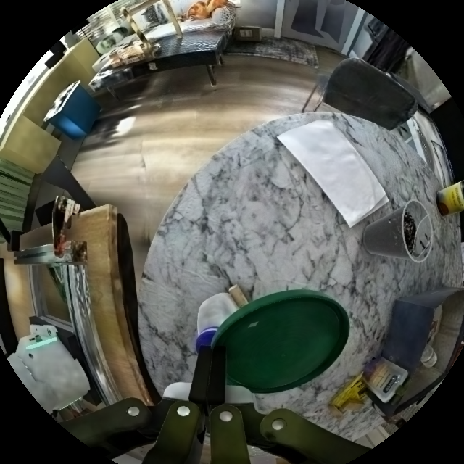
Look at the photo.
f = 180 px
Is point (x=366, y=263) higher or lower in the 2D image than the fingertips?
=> Higher
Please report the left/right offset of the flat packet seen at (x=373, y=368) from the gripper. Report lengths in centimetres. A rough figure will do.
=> 32 centimetres right
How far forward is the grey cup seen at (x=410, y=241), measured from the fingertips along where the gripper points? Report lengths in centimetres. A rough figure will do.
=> Roughly 11 centimetres
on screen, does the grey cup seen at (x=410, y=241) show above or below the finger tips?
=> Above
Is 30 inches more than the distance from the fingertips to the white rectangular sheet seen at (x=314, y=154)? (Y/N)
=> Y
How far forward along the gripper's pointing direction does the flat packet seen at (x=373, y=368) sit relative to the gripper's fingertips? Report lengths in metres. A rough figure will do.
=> Roughly 0.10 metres
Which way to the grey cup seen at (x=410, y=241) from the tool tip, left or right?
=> Right
